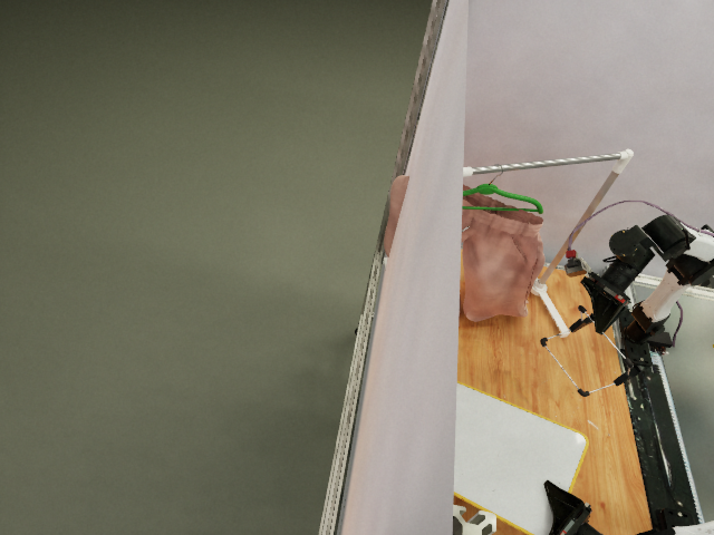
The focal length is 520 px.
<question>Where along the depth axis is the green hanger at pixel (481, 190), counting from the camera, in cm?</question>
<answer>Approximately 122 cm</answer>
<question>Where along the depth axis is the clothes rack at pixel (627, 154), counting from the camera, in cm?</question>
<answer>Approximately 127 cm</answer>
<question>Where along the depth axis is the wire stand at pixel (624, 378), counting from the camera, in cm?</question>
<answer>Approximately 121 cm</answer>
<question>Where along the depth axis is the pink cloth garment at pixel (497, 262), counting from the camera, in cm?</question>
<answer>Approximately 136 cm</answer>
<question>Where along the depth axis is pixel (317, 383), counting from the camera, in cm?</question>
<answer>Approximately 222 cm</answer>
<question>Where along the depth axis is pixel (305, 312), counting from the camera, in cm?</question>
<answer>Approximately 244 cm</answer>
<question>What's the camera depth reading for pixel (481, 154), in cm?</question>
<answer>Approximately 156 cm</answer>
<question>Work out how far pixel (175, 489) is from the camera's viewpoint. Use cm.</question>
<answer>Approximately 188 cm</answer>
